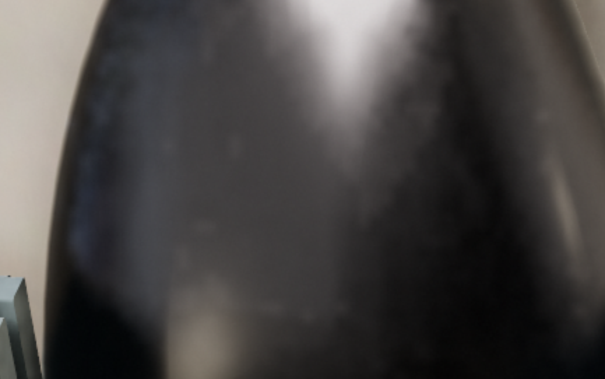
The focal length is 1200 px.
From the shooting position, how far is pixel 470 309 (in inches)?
2.77

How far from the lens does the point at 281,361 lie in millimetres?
72

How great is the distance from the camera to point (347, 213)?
2.78 inches

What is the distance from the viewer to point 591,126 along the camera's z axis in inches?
2.82

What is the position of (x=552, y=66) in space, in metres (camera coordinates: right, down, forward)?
(0.015, -0.007, 0.071)

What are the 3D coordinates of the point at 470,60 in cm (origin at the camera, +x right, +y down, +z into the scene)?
(1.0, -0.8, 6.9)

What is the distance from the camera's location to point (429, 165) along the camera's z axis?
70 millimetres

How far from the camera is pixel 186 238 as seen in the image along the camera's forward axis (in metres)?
0.072

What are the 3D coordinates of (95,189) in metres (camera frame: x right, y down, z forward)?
(-0.013, 0.000, 0.074)

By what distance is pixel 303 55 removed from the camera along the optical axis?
0.070 meters

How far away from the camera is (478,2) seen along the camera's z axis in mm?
69

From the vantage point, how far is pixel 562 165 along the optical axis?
0.229ft

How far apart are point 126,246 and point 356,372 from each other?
0.016 m

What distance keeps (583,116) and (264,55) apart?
0.064 feet

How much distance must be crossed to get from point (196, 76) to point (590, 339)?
2.8 cm
